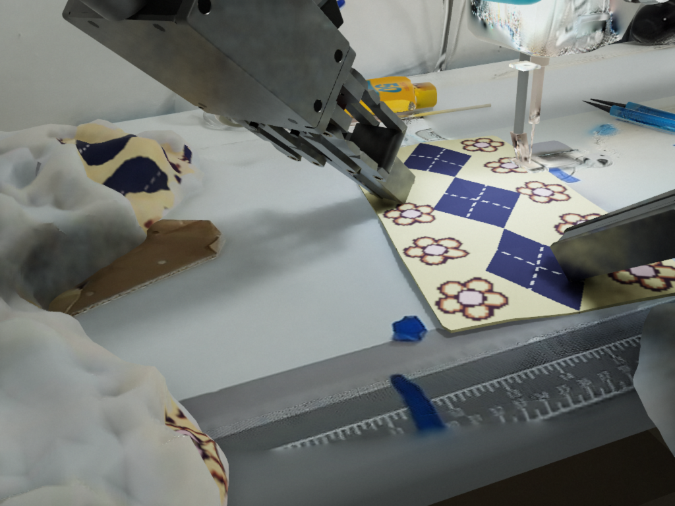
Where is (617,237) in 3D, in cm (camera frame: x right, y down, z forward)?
(12.4, -0.7, 24.4)

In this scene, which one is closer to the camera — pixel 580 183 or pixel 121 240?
pixel 121 240

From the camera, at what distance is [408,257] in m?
0.30

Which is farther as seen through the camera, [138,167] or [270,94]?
[138,167]

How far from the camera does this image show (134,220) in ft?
1.12

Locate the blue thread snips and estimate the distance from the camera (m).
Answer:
[641,112], 0.461 m

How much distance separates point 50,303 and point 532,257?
0.26 meters

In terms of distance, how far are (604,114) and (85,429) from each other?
490 millimetres

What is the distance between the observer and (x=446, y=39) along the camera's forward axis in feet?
2.21

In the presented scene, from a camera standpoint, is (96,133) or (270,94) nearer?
(270,94)

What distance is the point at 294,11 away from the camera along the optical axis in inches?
8.09

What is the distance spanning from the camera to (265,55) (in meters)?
0.20

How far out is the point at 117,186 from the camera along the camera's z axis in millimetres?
376

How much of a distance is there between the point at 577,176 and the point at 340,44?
22.8 centimetres

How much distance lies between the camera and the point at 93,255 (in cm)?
31.5

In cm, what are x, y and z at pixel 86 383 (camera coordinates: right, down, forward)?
(-8.1, 4.2, 17.8)

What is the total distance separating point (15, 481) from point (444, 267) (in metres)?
0.21

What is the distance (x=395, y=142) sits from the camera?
291mm
